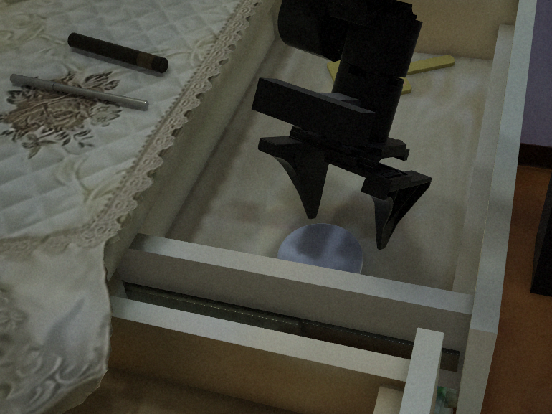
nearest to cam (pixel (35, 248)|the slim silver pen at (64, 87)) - Pixel (35, 248)
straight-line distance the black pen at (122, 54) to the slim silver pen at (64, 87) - 6.4 cm
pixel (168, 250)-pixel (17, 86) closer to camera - Pixel (168, 250)
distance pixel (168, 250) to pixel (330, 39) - 22.4 cm
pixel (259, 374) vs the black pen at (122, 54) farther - The black pen at (122, 54)
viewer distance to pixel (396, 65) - 56.9 cm
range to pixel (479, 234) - 61.7 cm
